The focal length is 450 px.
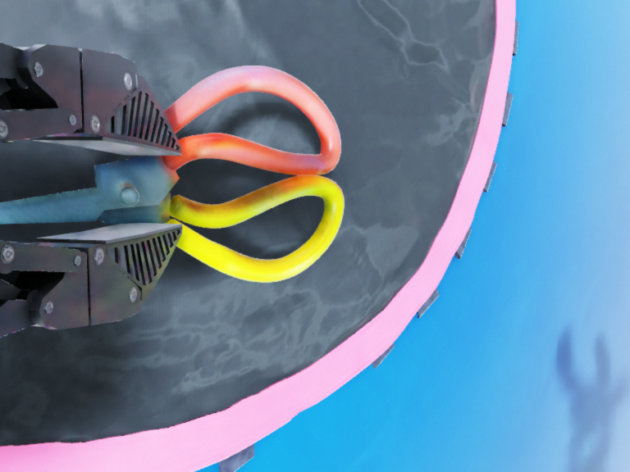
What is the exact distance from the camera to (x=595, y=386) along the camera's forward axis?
2.548 feet

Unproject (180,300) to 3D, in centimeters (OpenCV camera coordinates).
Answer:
(-8.8, 4.2, 29.3)

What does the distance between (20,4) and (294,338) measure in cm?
27.2

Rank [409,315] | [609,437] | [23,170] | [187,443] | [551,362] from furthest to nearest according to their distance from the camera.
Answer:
[609,437]
[551,362]
[409,315]
[187,443]
[23,170]

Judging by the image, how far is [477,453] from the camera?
1.828ft

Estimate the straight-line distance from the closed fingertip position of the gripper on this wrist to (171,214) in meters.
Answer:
0.015

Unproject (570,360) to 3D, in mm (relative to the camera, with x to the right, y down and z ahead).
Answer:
(385, 189, 701)

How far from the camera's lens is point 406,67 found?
16.10 inches

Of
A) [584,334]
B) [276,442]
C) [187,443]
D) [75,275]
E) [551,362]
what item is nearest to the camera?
[75,275]

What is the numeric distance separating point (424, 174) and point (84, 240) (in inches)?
13.42

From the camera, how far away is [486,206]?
0.516 meters

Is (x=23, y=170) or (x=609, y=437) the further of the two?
(x=609, y=437)

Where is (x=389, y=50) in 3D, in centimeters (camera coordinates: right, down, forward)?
(6.4, -16.0, 39.4)

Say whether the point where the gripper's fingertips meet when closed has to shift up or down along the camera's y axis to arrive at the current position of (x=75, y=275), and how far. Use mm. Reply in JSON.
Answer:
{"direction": "down", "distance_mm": 33}

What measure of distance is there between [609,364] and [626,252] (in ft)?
0.640

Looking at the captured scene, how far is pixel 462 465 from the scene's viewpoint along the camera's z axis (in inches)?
21.16

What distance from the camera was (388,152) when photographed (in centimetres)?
39.6

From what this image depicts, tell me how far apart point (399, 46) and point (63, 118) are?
0.343 m

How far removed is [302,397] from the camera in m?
0.369

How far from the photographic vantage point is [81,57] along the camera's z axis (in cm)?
12.7

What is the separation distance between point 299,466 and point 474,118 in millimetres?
370

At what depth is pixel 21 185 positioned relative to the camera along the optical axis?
0.232 m

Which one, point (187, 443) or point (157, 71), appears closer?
point (157, 71)

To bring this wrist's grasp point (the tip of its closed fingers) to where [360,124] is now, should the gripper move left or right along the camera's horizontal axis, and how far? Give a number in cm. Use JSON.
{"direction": "right", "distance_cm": 11.1}

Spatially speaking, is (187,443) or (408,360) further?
(408,360)

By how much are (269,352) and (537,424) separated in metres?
0.498

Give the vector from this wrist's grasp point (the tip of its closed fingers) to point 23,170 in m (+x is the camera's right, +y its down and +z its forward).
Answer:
(-0.079, -0.013, 0.028)
